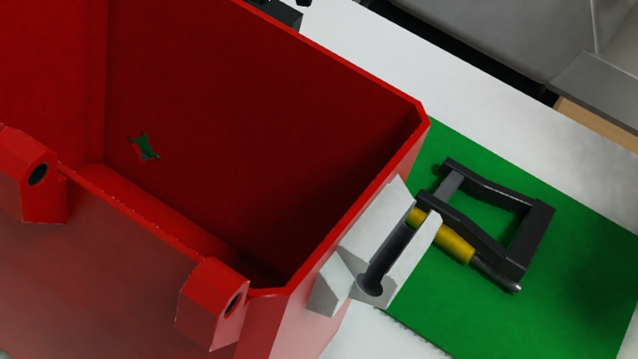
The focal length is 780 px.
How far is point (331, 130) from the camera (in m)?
0.312
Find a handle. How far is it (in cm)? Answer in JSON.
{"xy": [535, 214], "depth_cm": 44.0}
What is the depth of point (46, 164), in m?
0.214
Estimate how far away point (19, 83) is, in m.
0.325
